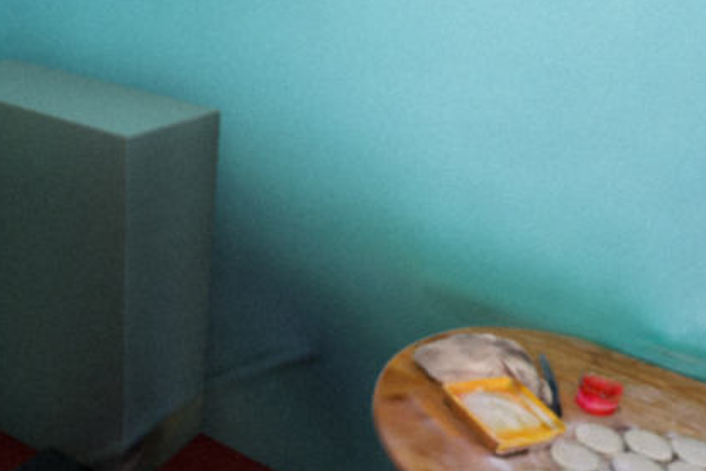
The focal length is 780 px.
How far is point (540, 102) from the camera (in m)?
1.425
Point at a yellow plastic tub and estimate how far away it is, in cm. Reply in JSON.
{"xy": [523, 426], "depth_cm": 118.3}
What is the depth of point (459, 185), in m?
1.564
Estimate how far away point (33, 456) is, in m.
2.008
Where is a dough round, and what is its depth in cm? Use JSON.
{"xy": [578, 454], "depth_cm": 115.4}
